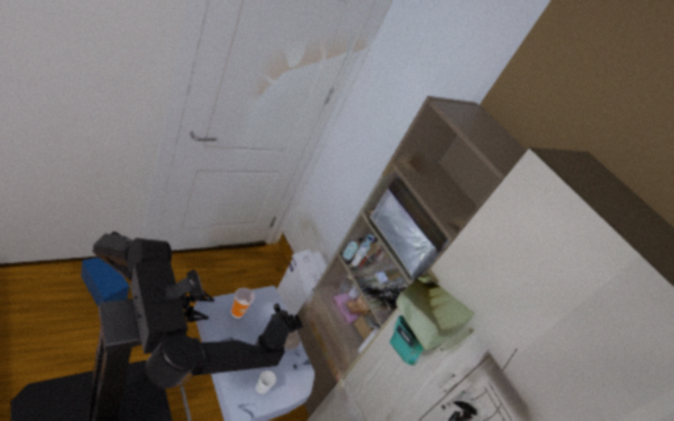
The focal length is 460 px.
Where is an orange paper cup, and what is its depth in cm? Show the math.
Pixel: (237, 307)
Endpoints: (238, 318), (246, 288)
Size in the image = √((246 - 238)² + (318 - 288)²) = 31 px
Actual size ≈ 14.6 cm
Depth = focal length × actual size / size in the image = 460 × 14.6 / 31 = 216.6 cm
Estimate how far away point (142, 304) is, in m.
1.376
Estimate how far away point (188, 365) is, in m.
1.303
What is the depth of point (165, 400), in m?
2.166
